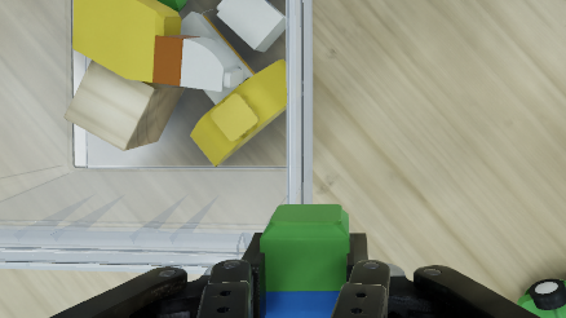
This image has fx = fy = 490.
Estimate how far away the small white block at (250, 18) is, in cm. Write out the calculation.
Real span ≈ 3.3 cm
Endpoints: (236, 33), (267, 0)
Span in the image = √((267 - 236)² + (33 - 0)²) = 45 px
Distance from the camera = focal length × real span / span in the image = 490 × 3.3 / 45 = 35.9 cm
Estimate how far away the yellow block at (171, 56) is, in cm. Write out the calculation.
Real span ≈ 12.0 cm
Endpoints: (73, 2), (229, 88)
Span in the image = √((229 - 73)² + (88 - 2)²) = 178 px
Distance from the camera = focal length × real span / span in the image = 490 × 12.0 / 178 = 33.0 cm
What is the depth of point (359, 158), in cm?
38.6
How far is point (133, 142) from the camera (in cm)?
35.2
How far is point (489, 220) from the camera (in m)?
0.378
